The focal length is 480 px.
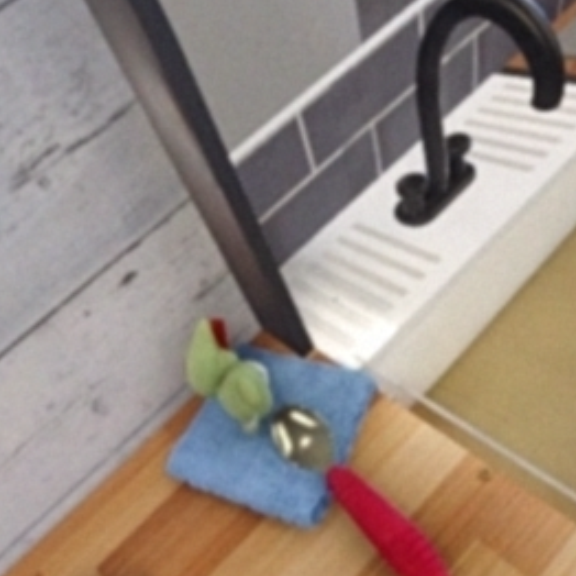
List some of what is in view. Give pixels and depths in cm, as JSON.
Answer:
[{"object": "spoon", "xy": [418, 563], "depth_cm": 20.6}, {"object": "green plush toy", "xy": [207, 348], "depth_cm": 27.9}]

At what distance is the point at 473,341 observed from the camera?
41.6 cm

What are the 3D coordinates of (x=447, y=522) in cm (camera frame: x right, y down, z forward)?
(8.0, 12.6, 22.7)

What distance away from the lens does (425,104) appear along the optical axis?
35.0 centimetres

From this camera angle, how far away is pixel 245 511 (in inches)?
10.25

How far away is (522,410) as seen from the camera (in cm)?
36.3

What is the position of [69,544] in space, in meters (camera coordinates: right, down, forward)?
(-0.143, 0.172, 0.276)

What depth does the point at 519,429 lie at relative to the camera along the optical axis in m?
0.35

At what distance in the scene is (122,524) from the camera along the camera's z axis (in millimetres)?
276

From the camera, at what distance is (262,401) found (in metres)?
0.27

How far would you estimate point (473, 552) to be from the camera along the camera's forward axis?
21.4 centimetres
